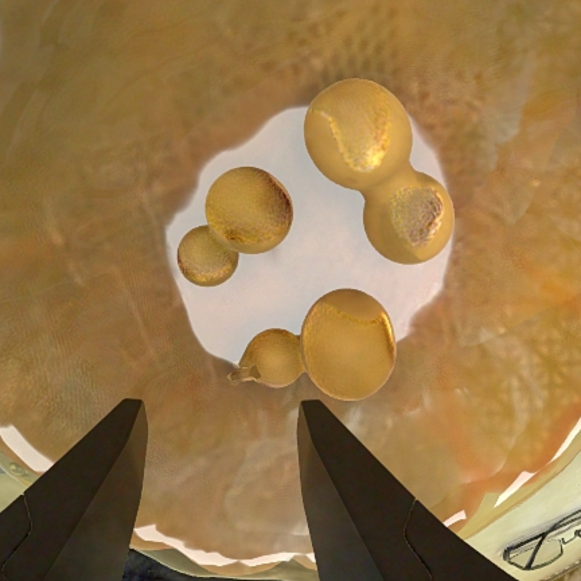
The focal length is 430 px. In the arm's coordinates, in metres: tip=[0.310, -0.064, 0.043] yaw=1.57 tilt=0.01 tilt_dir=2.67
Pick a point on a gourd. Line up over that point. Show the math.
Gourd: at (331, 331)
Where the gripper would land: (225, 293)
Offset right in the image: about 0.030 m
Offset up in the image: about 0.000 m
Image right, in the arm's axes = (cos(yaw), sin(yaw)) = (cos(1.57), sin(1.57)) = (0.001, 1.000)
Image up, in the arm's axes = (-sin(yaw), cos(yaw)) = (-1.000, 0.001)
Move = offset right * image right + offset up * image up = 0.030 * (0.001, 1.000) + 0.000 * (-1.000, 0.001) = (0.000, 0.030) m
Goal = tip + move = (0.310, -0.064) + (0.000, 0.030) = (0.310, -0.034) m
Distance to move = sqrt(0.000^2 + 0.030^2) = 0.030 m
Lined up before the move (within 0.02 m)? 0.030 >= 0.02, so no
